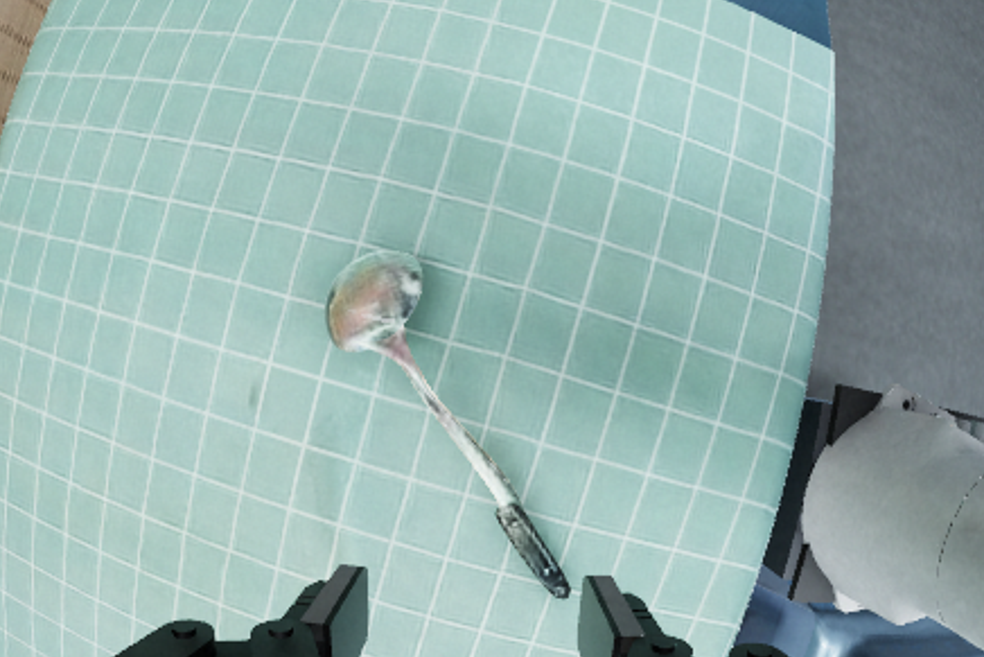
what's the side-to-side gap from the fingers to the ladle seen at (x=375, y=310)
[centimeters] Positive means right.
-6.0
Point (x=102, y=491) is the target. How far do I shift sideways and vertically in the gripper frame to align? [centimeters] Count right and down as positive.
(-29.8, +4.0)
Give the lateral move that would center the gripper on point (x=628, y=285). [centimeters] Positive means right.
+9.8
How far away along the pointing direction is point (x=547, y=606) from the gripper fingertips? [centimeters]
24.1
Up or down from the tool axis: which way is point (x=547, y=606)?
down
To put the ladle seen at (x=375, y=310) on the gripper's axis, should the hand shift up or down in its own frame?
up
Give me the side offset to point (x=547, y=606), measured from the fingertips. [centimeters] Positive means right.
+4.7
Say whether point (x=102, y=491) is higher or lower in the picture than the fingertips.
higher
